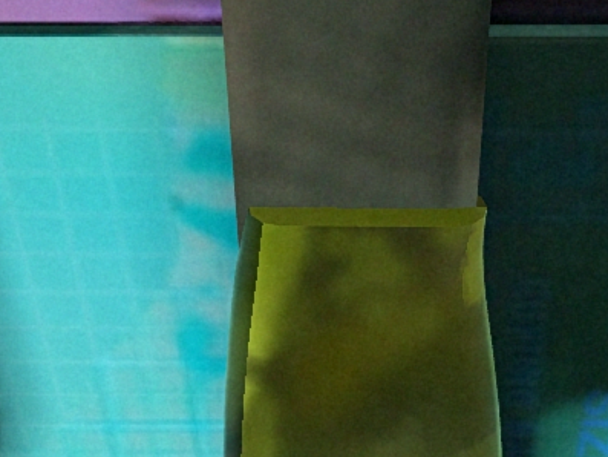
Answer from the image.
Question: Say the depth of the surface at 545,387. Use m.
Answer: ~0.13 m

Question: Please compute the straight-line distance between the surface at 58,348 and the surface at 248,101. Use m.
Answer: ~0.05 m

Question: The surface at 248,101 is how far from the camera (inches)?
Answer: ~3 in

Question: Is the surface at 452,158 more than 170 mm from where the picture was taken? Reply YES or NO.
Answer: NO

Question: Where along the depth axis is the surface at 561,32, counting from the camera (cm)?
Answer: ~10 cm

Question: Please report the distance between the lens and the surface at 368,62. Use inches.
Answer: ~3 in

